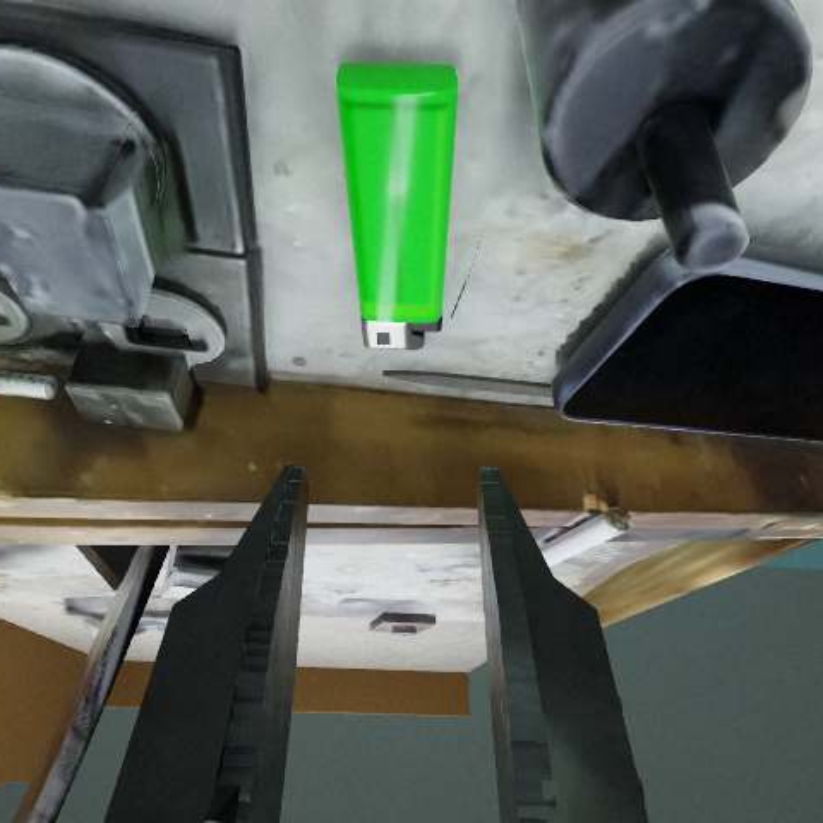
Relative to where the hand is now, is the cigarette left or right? right
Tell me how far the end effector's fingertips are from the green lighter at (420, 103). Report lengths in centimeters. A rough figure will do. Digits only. 7
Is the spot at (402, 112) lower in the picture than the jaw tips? no
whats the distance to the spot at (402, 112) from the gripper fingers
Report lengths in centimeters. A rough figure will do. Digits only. 7
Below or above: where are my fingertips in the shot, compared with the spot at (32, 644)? above
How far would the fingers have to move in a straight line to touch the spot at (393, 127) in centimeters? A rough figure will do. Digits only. 6
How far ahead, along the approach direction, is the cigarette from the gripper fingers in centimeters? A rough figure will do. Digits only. 5
